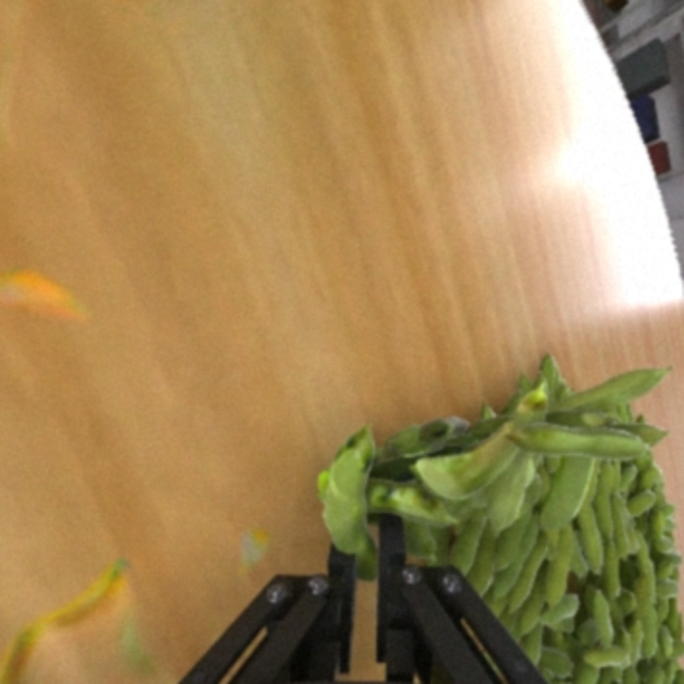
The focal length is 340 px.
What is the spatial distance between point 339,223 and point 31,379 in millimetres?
114

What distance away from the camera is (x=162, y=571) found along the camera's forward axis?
11.0 cm

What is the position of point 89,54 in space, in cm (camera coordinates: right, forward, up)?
(-7.2, 11.3, 8.4)

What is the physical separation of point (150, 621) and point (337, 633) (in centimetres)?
5.9

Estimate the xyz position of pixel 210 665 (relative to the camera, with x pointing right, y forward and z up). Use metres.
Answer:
(-0.026, 0.075, -0.068)

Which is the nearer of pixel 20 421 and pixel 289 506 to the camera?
pixel 20 421

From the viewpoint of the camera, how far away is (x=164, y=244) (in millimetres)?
119

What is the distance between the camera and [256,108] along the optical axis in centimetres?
13.9

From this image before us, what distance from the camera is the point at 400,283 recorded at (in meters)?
0.172

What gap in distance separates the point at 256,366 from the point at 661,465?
1.789ft

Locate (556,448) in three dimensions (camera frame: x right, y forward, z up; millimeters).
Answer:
(60, 87, -30)

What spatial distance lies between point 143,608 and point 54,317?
86 millimetres

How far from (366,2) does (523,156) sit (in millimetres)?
153

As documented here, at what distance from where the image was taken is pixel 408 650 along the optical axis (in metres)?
0.073

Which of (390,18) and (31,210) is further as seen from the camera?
(390,18)

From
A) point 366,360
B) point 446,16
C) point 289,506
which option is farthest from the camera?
point 446,16

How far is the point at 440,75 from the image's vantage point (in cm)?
20.4

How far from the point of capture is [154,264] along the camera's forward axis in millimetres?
117

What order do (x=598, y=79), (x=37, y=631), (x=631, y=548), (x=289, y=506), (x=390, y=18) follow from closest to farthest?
(x=37, y=631) < (x=289, y=506) < (x=390, y=18) < (x=631, y=548) < (x=598, y=79)

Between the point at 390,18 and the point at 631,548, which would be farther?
the point at 631,548

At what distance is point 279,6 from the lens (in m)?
0.149

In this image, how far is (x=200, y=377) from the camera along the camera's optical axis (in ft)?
0.395

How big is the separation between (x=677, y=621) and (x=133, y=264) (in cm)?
46.4
